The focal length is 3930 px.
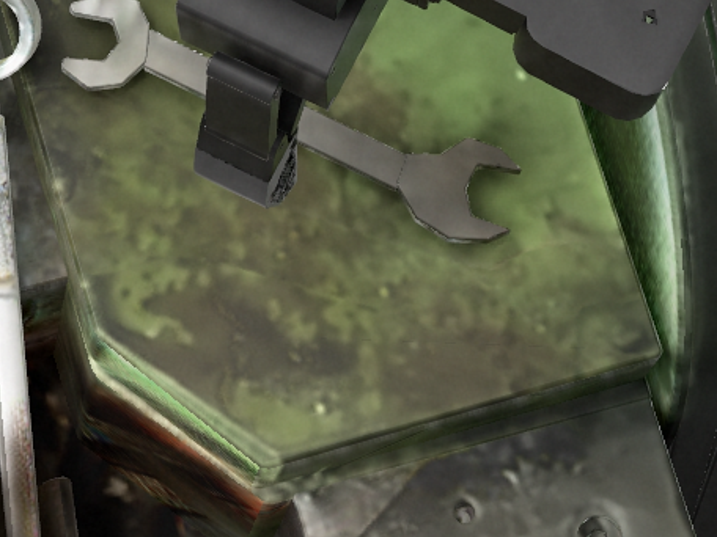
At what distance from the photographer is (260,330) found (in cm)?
137.1

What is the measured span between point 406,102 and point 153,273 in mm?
111

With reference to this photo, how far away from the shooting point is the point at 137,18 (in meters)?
1.390

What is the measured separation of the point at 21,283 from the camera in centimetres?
139.5

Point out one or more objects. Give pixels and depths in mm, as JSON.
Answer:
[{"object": "open-end wrench", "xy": [431, 193], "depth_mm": 1385}]

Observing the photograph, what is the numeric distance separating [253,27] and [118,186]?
173mm

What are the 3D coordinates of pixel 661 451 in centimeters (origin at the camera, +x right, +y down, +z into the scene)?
(10.9, 6.6, 141.3)

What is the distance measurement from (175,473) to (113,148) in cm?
13.1

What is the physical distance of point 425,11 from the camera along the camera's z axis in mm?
1411

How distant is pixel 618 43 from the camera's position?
1179 millimetres

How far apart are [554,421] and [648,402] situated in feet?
0.117

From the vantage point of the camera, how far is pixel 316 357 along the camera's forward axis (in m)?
1.371

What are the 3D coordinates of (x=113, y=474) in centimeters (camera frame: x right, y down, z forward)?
(-9.3, 7.8, 149.0)

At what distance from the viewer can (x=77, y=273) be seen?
53.95 inches

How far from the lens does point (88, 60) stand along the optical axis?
138.4 cm
